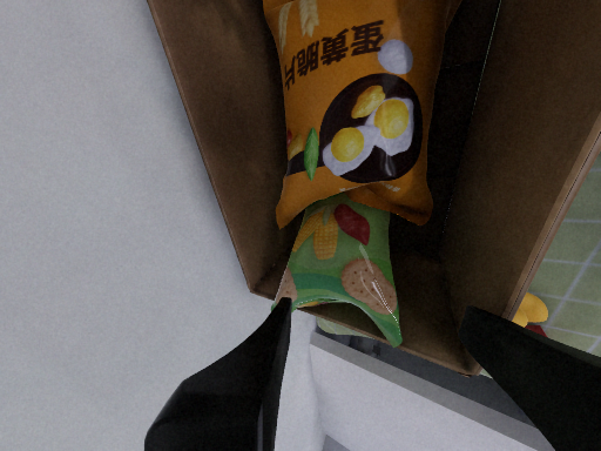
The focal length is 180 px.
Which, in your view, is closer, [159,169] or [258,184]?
[159,169]

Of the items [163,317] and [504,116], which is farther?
[163,317]

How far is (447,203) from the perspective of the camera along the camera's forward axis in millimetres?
203

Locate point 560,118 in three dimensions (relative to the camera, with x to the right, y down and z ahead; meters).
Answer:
(0.104, -0.043, 0.071)

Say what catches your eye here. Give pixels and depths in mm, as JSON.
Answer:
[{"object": "green chip bag", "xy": [340, 241], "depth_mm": 149}, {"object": "orange chip bag", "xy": [356, 123], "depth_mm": 122}]

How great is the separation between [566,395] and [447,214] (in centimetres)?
18.2

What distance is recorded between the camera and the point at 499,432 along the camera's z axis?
0.30 meters

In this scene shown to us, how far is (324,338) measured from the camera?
457mm

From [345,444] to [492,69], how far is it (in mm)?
1063

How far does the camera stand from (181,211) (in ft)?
0.50

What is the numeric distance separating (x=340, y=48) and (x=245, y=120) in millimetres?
108

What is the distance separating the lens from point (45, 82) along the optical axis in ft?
0.29

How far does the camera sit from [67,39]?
0.308 feet

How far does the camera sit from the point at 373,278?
0.13 metres

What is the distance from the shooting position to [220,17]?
0.15 metres

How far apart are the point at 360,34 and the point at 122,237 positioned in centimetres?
20.8

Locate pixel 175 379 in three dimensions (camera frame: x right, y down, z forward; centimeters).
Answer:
(-11.5, 14.2, 16.3)

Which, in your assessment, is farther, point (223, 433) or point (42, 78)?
point (42, 78)
